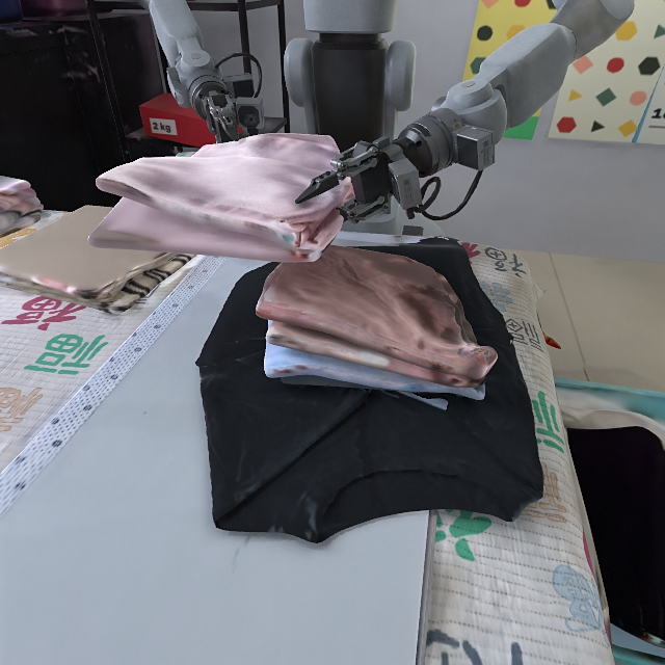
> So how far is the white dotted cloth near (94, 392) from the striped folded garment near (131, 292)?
approx. 232 millimeters
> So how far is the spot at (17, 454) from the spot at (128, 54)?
approx. 1499 millimeters
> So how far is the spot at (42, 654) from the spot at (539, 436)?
approx. 524 millimeters
